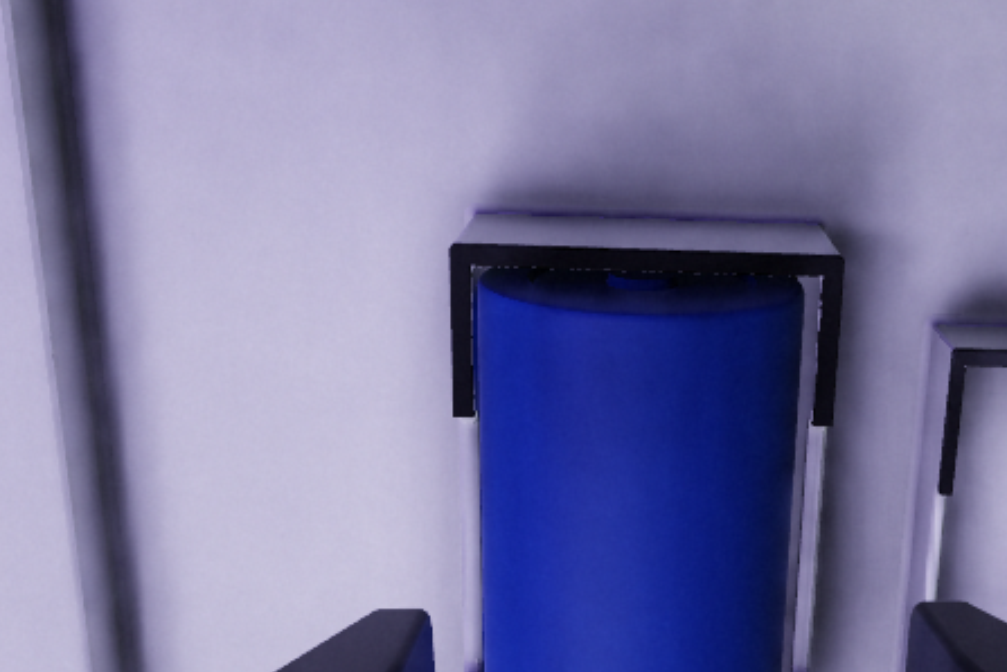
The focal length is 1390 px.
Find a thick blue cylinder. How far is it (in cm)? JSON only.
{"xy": [627, 479], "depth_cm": 13.0}
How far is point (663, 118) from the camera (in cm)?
15.1
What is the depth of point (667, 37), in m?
0.148
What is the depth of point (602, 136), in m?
0.151
